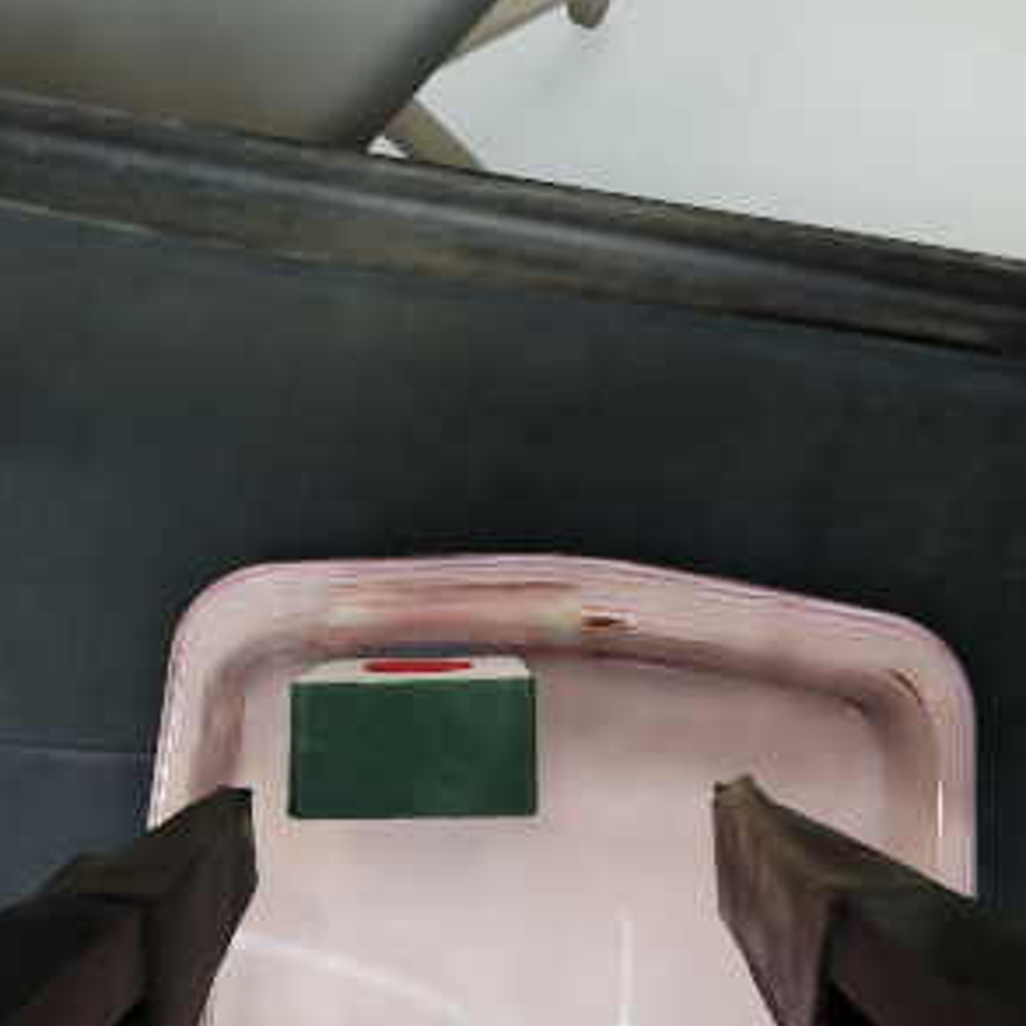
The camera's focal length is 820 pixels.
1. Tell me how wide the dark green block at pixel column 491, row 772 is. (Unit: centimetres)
approximately 3.6 centimetres
